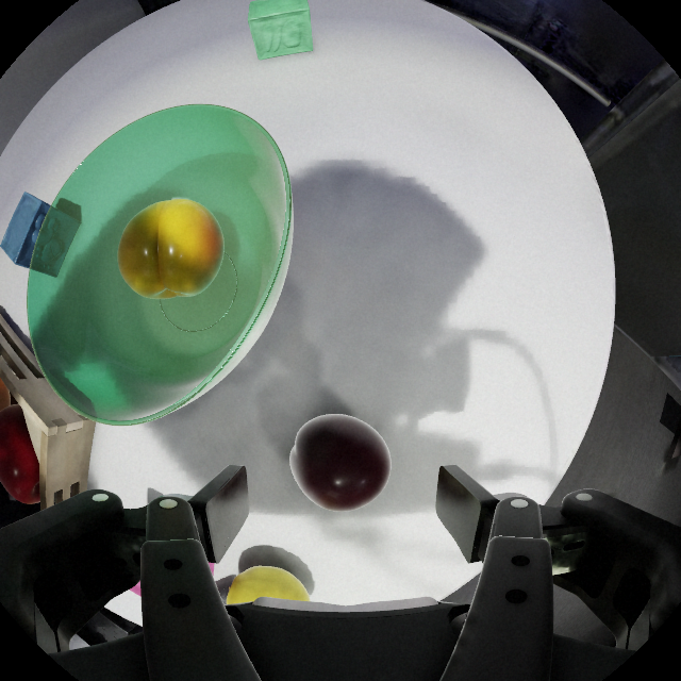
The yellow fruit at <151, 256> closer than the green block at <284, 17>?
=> Yep
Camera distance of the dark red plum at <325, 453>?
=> Around 124 mm
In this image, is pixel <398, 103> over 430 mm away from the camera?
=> Nope
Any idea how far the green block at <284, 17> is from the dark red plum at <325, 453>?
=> Around 333 mm
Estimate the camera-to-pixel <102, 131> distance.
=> Around 185 mm
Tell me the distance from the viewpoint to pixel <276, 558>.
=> Around 165 mm
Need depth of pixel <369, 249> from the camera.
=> Around 176 mm
